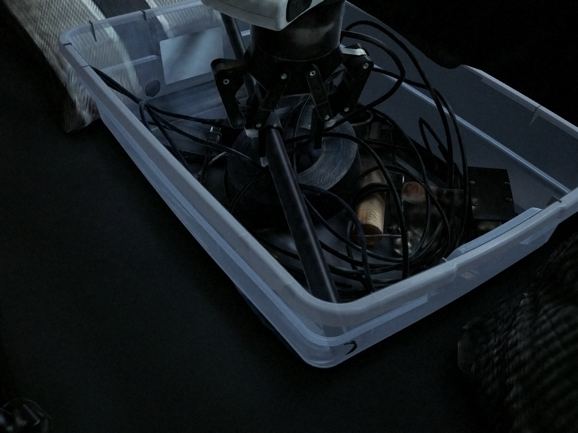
| spatial distance the spot at pixel (x=566, y=20) to the black rod @ (x=303, y=243) | 38.1cm |
| spatial distance the spot at pixel (x=83, y=410) to the spot at pixel (x=246, y=226) | 25.6cm |
| spatial distance the spot at pixel (x=165, y=1) to the spot at pixel (x=493, y=385) | 68.2cm |
| spatial distance the spot at pixel (x=176, y=328) to the spot at pixel (x=396, y=21) | 48.7cm |
| depth of the black rod @ (x=303, y=243) | 57.2cm |
| range to the spot at pixel (x=566, y=20) | 64.4cm |
| the spot at pixel (x=165, y=1) distance to camera | 86.6cm |
